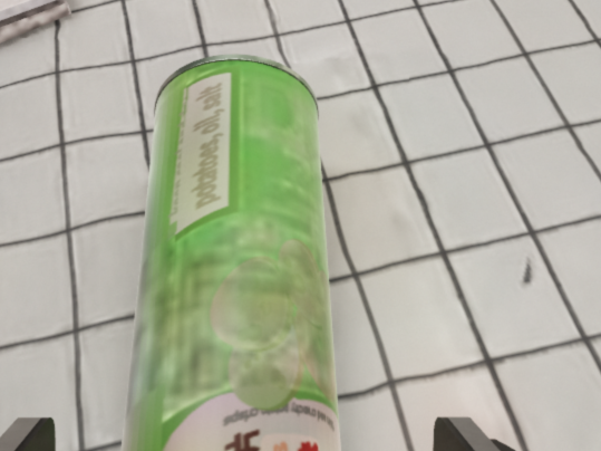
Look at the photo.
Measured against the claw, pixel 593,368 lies right.
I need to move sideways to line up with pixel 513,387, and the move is 9.7 cm right.
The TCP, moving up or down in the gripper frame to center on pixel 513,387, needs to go 1.5 cm down.
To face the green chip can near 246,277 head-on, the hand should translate 0.0 cm right and 3.3 cm up.
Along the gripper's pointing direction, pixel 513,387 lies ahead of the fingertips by 7.5 cm.
